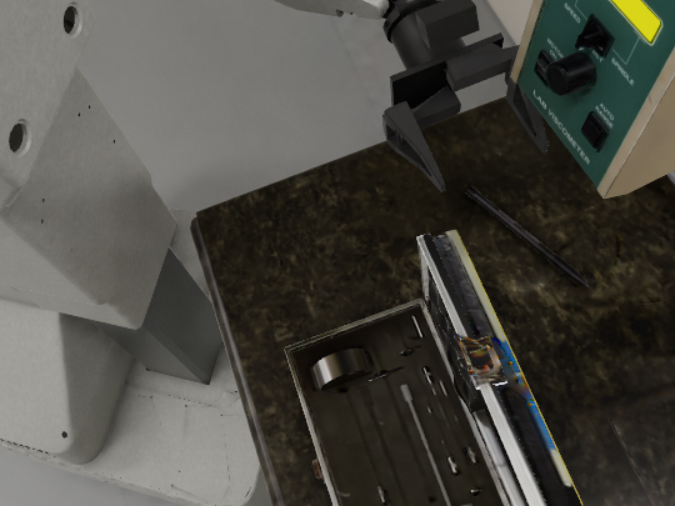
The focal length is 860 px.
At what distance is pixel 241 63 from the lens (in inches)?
80.52

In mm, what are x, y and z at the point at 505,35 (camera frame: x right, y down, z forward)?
(386, -509, 1981)

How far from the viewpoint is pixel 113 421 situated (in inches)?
59.05

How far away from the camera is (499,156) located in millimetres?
855

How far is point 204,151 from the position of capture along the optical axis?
77.29 inches

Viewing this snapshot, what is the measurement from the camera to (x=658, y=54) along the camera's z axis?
0.422 meters

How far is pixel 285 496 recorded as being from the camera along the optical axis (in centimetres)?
76.0

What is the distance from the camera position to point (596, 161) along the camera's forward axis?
1.687ft

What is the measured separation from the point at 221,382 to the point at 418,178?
0.767 m

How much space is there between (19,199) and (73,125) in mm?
110

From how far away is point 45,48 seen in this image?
0.678m

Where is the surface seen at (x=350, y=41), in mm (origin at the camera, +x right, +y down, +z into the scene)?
(29, -512, 2029)

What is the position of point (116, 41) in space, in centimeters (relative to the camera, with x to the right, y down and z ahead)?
(-57.1, -54.6, 212.0)

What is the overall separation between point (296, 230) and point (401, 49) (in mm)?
210

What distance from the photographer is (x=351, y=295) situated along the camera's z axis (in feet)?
2.691
